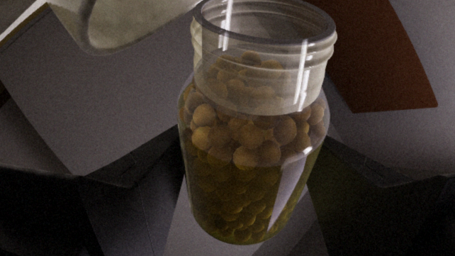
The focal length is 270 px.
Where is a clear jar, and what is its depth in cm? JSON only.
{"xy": [242, 147], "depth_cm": 6.4}
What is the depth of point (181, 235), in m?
1.477
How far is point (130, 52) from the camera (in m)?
1.426
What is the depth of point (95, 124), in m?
1.331
